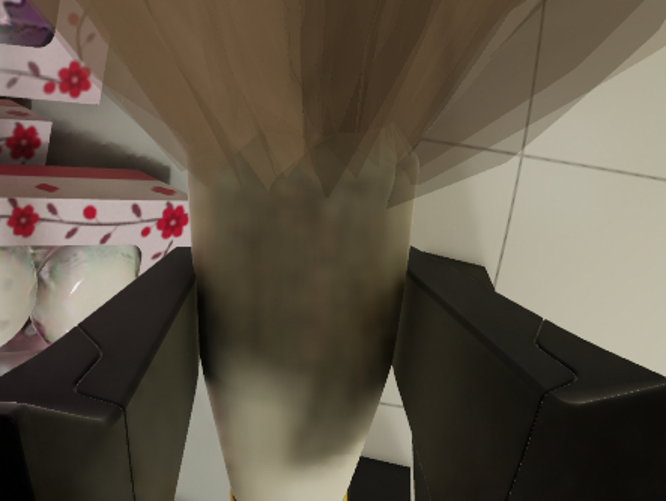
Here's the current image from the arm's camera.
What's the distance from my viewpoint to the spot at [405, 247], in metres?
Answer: 0.093 m
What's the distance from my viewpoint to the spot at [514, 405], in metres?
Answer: 0.070 m
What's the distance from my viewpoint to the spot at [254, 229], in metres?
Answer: 0.083 m
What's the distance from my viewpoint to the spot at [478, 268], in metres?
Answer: 1.413 m
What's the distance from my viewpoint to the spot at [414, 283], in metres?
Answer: 0.096 m
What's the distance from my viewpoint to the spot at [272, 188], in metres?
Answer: 0.080 m
